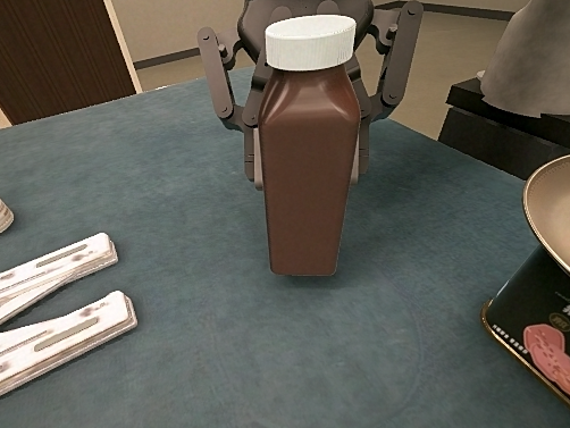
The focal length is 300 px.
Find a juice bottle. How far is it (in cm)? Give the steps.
Location: (290, 140)
Opposite edges: (261, 169), (352, 169)
Size in pixels = 352 - 261 = 91 px
Actual size: about 4.9 cm
Distance = focal length * actual size / size in pixels = 300 * 4.9 / 91 = 16.2 cm
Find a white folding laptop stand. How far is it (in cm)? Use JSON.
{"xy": [15, 367], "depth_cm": 20.2}
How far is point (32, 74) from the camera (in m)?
0.924
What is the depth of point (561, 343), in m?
0.158
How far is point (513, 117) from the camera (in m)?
0.373
